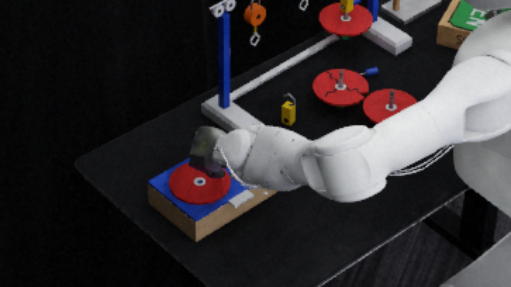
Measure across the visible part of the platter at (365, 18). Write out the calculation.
Actual size: about 12.3 cm
Opposite edges: (319, 19), (373, 19)
Apparent size = 373 - 319 = 54 px
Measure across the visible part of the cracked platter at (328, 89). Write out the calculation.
Actual size: about 12.4 cm
Opposite edges: (312, 87), (368, 87)
Apparent size = 368 - 312 = 56 px
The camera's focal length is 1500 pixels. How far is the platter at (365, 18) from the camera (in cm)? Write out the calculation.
Depth = focal length * actual size / apparent size = 1500 * 12.3 / 54 = 341.7 cm
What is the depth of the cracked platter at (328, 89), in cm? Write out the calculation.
Depth = focal length * actual size / apparent size = 1500 * 12.4 / 56 = 332.1 cm
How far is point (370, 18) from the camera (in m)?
3.46
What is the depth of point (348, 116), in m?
3.31
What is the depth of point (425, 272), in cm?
398.4
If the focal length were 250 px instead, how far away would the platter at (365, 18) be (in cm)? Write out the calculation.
Depth = focal length * actual size / apparent size = 250 * 12.3 / 54 = 56.9 cm
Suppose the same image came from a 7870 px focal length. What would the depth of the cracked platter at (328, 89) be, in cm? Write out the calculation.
Depth = focal length * actual size / apparent size = 7870 * 12.4 / 56 = 1742.6 cm
